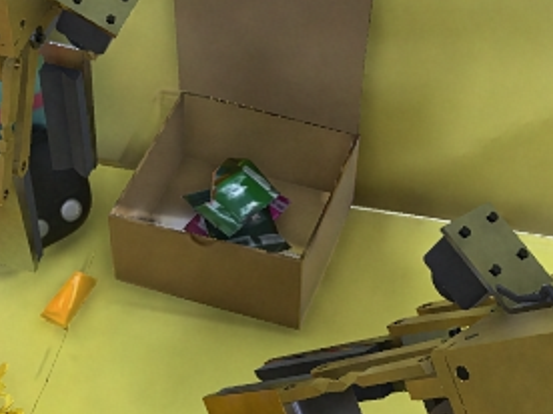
Q1. Give an estimate of the distance between the open brown box seen at (229, 27) and the spot at pixel (215, 3). I need it in cm.
A1. approx 1.6 cm

Q2. Need to know how much deeper the spot at pixel (197, 149) is than the spot at pixel (83, 87). I need it in cm.
A2. Approximately 14.3 cm.

Q3. What depth would a depth sensor at the camera report for the spot at pixel (215, 3) (cm)?
A3. Approximately 72.1 cm.

Q4. Which object has the greater depth, the spot at pixel (333, 409) or the spot at pixel (89, 283)?
A4. My answer is the spot at pixel (89, 283).

Q5. distance camera the open brown box seen at (229, 27)
I need it in cm.
A5. Approximately 73.0 cm.

Q6. What is the distance between the camera and the spot at pixel (183, 57) (cm)?
A6. It's about 75.8 cm away.

Q7. What's the distance between the spot at pixel (265, 301) and the spot at pixel (333, 409) (cm)?
A7. Approximately 24.4 cm.

